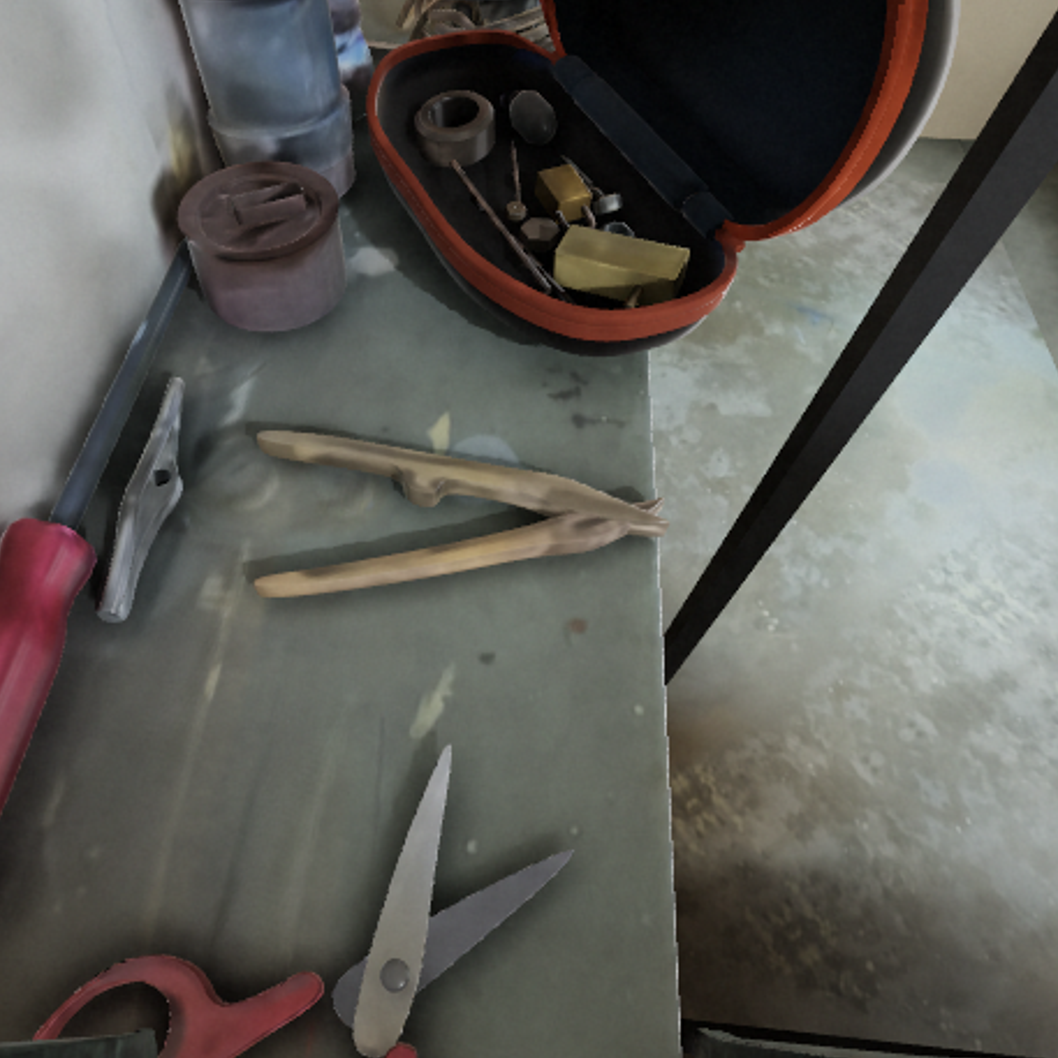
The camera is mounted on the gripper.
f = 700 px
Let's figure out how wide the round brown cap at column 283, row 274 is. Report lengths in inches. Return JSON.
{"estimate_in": 2.0}
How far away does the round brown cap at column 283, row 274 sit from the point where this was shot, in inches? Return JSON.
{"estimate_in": 9.1}
